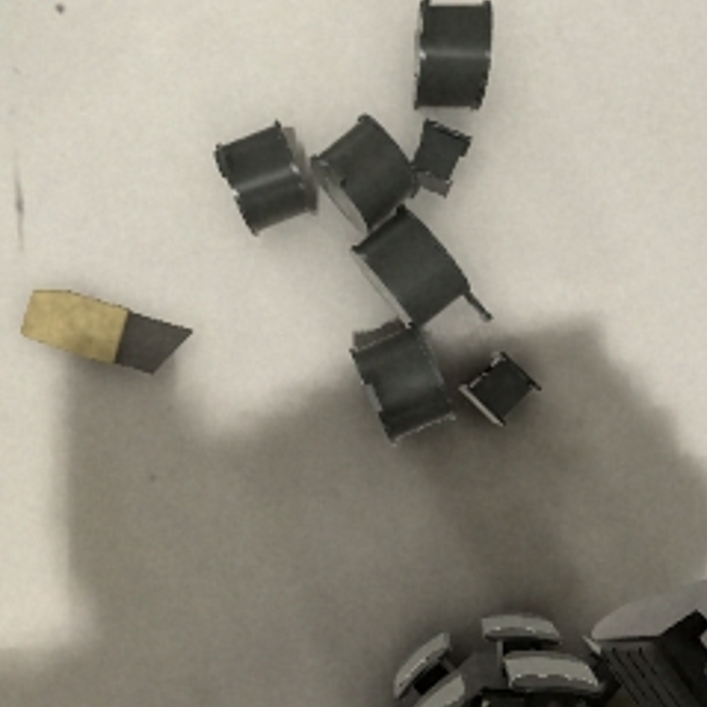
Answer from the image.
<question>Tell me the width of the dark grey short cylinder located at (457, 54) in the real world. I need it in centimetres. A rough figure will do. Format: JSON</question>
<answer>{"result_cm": 2}</answer>
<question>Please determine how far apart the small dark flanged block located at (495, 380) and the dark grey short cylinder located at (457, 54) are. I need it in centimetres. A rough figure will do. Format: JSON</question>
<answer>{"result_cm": 10}</answer>
